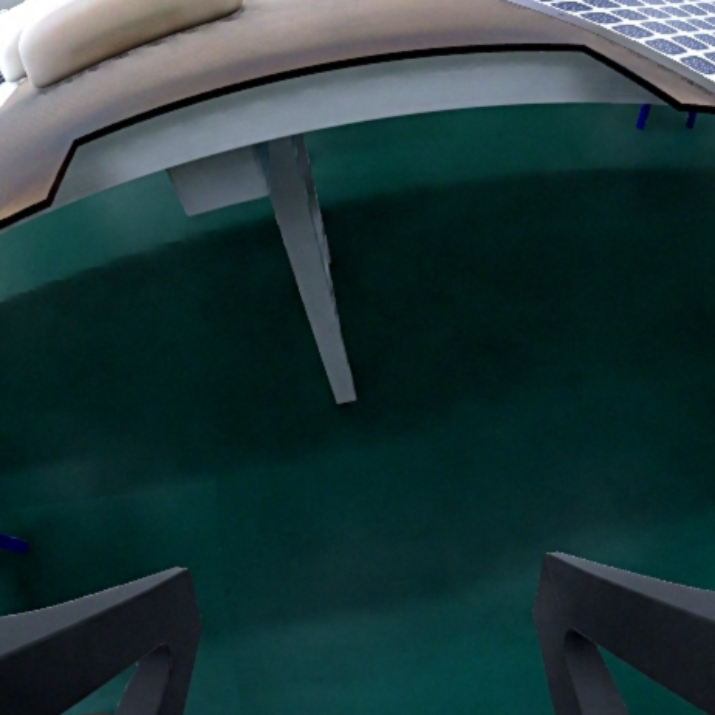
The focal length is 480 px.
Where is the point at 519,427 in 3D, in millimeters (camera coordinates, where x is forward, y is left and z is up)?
(872, -308, -133)

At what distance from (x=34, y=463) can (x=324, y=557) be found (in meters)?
0.740

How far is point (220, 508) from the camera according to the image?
2.799 ft

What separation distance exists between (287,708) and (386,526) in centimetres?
36.9

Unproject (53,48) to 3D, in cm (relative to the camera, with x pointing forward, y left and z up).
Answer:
(15.3, 13.5, 13.9)

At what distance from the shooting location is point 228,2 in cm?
16.6

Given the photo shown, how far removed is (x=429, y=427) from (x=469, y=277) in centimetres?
38.8

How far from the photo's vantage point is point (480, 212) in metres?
1.194

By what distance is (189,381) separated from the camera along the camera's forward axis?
1.015 m

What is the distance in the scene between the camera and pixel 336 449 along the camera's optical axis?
0.893m

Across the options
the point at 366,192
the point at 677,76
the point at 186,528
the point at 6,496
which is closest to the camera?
the point at 677,76

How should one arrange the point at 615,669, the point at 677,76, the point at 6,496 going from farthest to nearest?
1. the point at 6,496
2. the point at 615,669
3. the point at 677,76

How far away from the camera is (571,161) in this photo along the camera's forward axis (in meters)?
1.293

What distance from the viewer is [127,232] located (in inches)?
52.71

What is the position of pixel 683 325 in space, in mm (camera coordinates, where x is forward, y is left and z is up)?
(947, -764, 84)

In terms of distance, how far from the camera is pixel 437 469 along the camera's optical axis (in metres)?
0.849

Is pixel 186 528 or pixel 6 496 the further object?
pixel 6 496

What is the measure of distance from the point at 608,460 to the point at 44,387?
132.4 centimetres

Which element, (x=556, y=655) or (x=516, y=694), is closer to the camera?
(x=556, y=655)

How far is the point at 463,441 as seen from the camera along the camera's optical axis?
87.1 centimetres

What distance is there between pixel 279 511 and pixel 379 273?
0.586 m

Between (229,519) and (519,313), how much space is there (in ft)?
2.417
